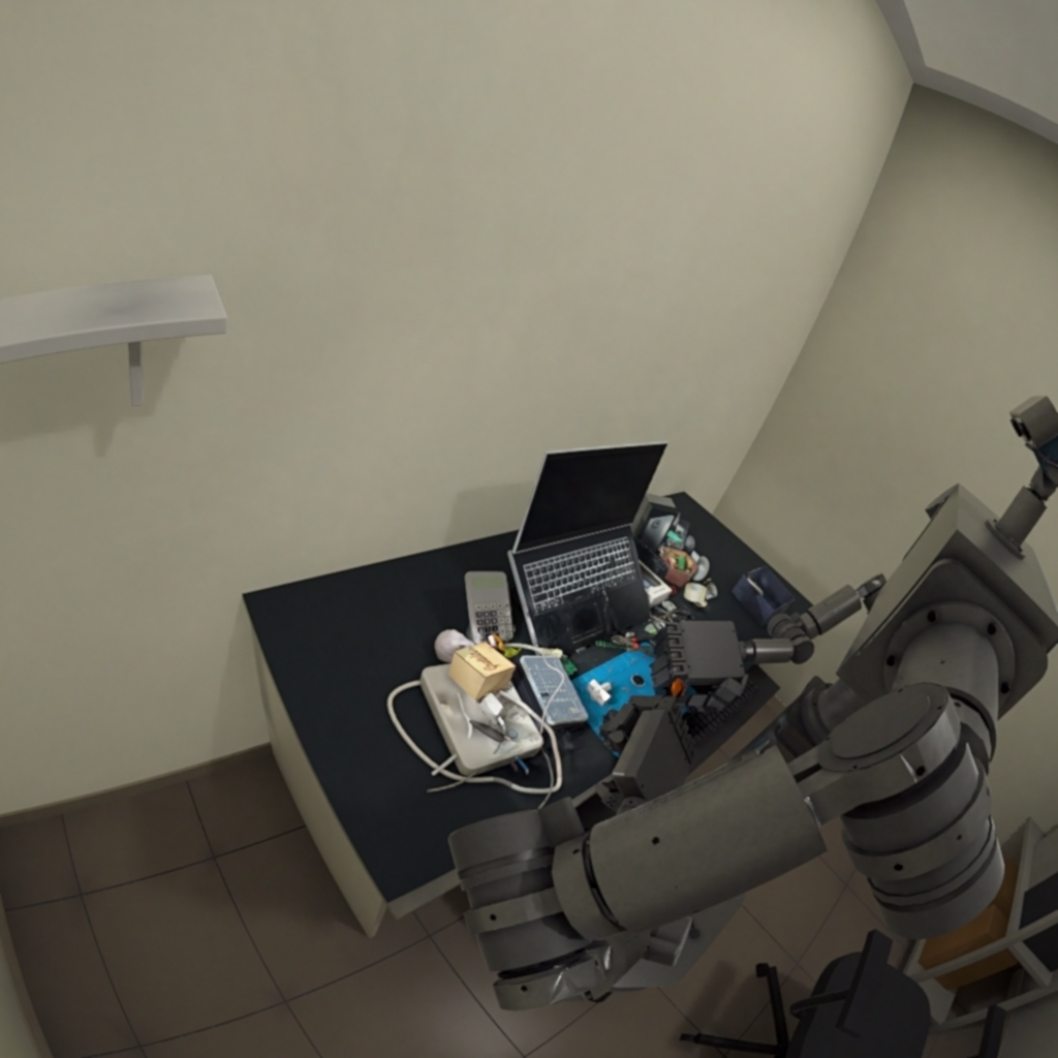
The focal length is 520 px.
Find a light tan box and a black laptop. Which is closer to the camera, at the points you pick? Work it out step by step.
Light tan box: pixel (489, 675), depth ≈ 87.2 cm
Black laptop: pixel (594, 592), depth ≈ 118.0 cm
Comparison: 87.2 < 118.0
Answer: light tan box
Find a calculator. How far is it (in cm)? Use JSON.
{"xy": [494, 586], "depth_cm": 103.8}
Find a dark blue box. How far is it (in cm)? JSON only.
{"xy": [781, 598], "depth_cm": 148.0}
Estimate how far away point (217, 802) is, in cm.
119.1
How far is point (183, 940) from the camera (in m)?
0.837
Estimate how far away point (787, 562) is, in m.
2.032
